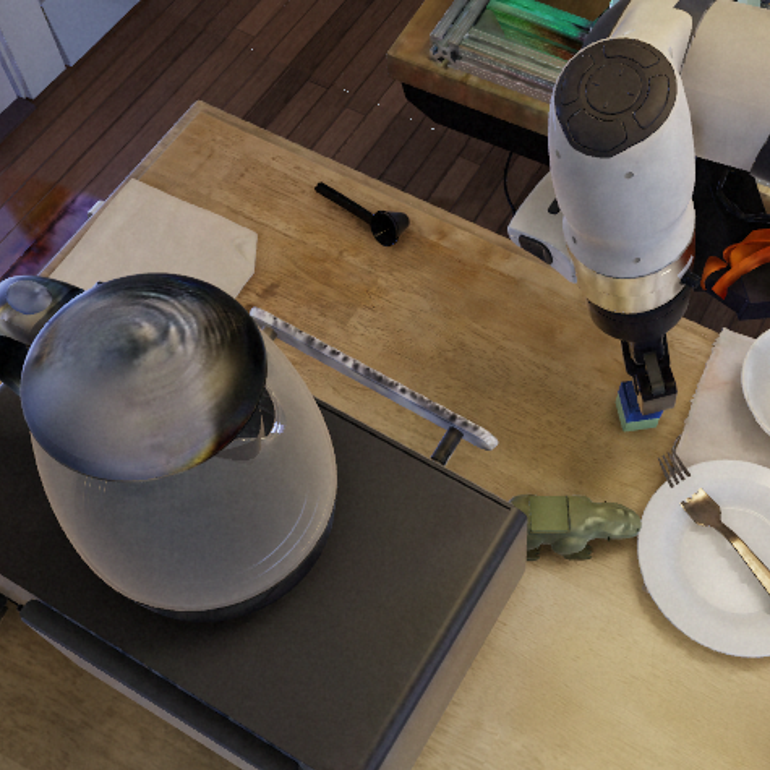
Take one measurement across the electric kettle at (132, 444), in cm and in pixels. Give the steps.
Physical span ≈ 13.6 cm
Edge pixels: (42, 482), (299, 375)
Span in the image = √((299 − 42)² + (482 − 375)²) = 278 px
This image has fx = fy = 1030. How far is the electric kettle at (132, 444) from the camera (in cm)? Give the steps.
Depth = focal length × physical span ÷ span in the image = 1030 × 13.6 ÷ 278 = 50.4 cm
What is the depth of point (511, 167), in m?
2.26
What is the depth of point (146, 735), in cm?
79.3
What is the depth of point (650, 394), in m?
0.77
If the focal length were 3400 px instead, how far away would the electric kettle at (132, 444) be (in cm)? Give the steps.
Depth = focal length × physical span ÷ span in the image = 3400 × 13.6 ÷ 278 = 166.3 cm
